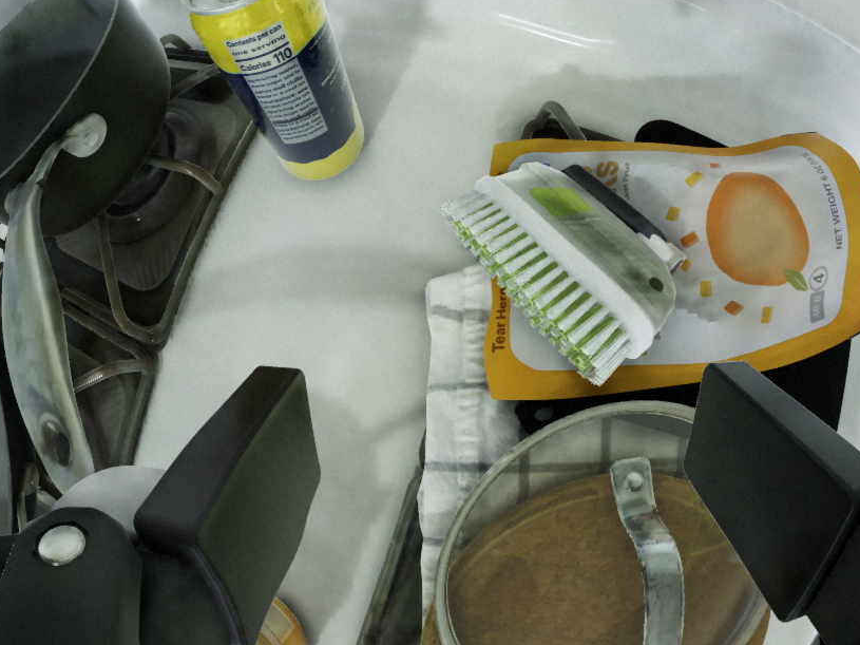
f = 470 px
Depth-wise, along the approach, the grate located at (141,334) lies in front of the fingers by one hundred fifty millimetres.
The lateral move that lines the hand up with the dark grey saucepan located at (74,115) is two hundred one millimetres left.
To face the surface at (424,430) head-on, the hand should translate twenty-nine millimetres left and one hundred two millimetres down.
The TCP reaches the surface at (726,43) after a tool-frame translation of one hundred sixty-one millimetres right, one hundred twenty-one millimetres up and two hundred eight millimetres forward.
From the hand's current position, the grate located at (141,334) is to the left.
